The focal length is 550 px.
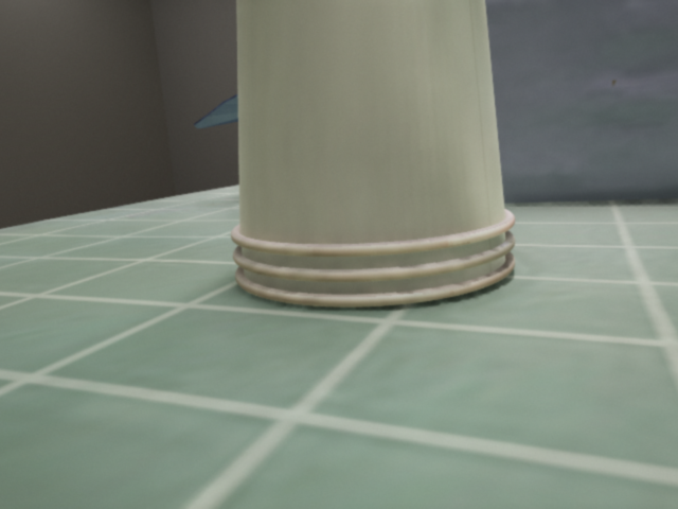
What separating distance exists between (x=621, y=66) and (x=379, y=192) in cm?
16.6

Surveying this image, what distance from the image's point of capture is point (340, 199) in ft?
0.368

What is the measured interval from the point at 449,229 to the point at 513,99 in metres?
0.146

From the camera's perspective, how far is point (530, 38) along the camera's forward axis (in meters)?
0.228

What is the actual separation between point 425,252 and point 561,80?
15.5cm

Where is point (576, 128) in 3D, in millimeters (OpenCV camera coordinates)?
(102, -54, 233)

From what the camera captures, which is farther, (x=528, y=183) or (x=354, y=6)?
(x=528, y=183)

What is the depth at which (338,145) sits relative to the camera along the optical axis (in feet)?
0.364

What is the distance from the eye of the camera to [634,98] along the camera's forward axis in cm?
22.0

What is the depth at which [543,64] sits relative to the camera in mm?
229

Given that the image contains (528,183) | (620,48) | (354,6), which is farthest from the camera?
(528,183)

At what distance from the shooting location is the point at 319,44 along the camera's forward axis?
10.9cm

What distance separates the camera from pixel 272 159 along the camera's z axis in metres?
0.118

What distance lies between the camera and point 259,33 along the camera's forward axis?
11.7 cm

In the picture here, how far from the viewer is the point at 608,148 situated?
230mm

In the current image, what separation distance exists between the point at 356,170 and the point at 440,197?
0.061 ft

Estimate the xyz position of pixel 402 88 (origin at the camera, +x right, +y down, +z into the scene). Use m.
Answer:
(0.013, -0.033, 0.109)

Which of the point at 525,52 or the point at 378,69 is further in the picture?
the point at 525,52

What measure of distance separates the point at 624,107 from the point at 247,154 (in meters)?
0.172

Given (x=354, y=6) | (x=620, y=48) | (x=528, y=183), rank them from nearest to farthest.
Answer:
(x=354, y=6) < (x=620, y=48) < (x=528, y=183)

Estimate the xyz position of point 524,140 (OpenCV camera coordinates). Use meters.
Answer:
(0.082, -0.050, 0.240)

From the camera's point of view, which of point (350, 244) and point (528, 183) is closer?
point (350, 244)
